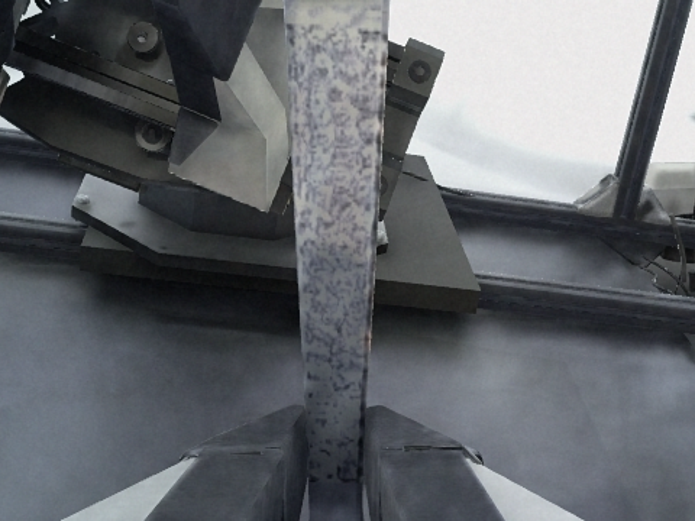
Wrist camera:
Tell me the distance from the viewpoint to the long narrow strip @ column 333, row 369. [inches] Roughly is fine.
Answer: 6
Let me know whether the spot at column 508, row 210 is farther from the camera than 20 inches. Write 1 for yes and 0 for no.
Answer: 1
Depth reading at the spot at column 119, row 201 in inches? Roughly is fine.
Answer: 27
